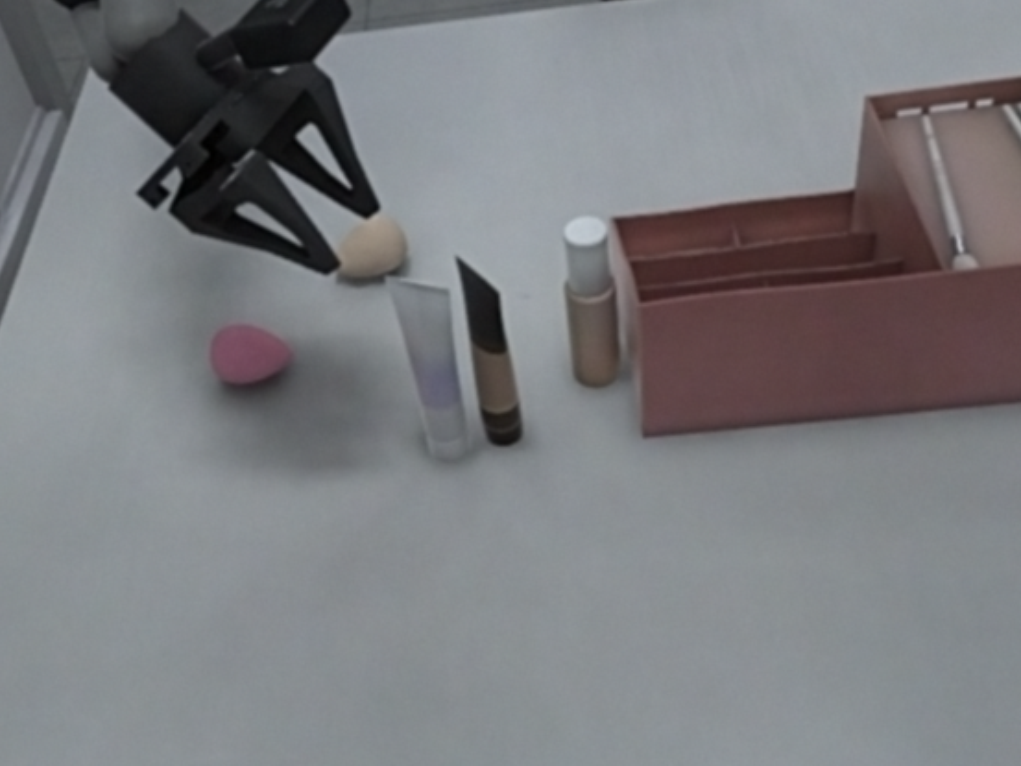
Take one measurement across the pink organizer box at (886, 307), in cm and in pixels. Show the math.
Actual span ≈ 18.8 cm
Edge pixels: (862, 117), (900, 415)
Span in the image = sqrt((900 - 862)^2 + (415 - 117)^2) = 300 px
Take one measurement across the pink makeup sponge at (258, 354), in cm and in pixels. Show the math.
Actual span ≈ 5.6 cm
Edge pixels: (208, 354), (293, 354)
Span in the image = 293 - 208 = 85 px
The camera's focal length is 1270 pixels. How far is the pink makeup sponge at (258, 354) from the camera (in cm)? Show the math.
Depth = focal length * actual span / span in the image = 1270 * 5.6 / 85 = 83.7 cm
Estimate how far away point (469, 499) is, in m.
0.748
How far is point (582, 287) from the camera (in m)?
0.735
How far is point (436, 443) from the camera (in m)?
0.758
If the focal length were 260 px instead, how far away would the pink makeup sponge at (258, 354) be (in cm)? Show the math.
Depth = focal length * actual span / span in the image = 260 * 5.6 / 85 = 17.1 cm
